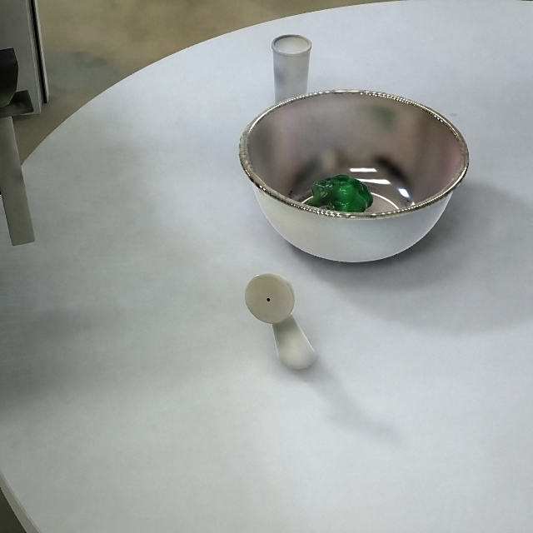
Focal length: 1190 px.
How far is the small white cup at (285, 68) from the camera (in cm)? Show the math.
Actual size: about 3.2 cm
Opposite edges: (273, 69), (308, 67)
Size in the image = sqrt((308 - 273)^2 + (69 - 67)^2) = 35 px
Distance from the camera = focal length * actual size / size in the image = 1190 * 3.2 / 35 = 108.8 cm
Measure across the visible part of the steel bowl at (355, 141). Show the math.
Actual size: about 17.0 cm
Opposite edges: (246, 175), (465, 175)
Size in the image = 465 - 246 = 219 px
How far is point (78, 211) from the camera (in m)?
1.01
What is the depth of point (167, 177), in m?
1.05
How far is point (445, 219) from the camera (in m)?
1.01
